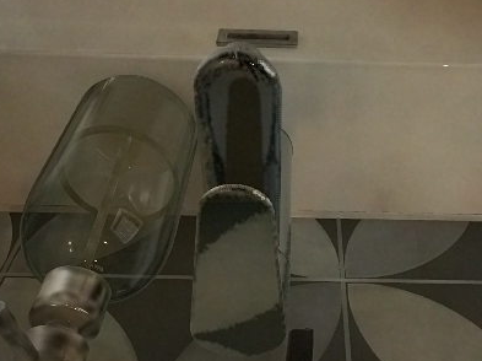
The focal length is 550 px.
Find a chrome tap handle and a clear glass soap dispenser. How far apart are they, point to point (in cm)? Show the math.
Chrome tap handle: pixel (237, 324), depth ≈ 25.6 cm
Clear glass soap dispenser: pixel (128, 133), depth ≈ 28.5 cm
Offset in the image plane ≈ 11.3 cm
Depth offset = 28.5 − 25.6 = 2.9 cm
Straight-line distance = √(offset in the image plane² + depth offset²) = √(11.3² + 2.9²) = 11.7 cm
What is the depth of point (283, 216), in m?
0.302
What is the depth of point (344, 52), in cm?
33.2
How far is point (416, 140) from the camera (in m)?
0.365
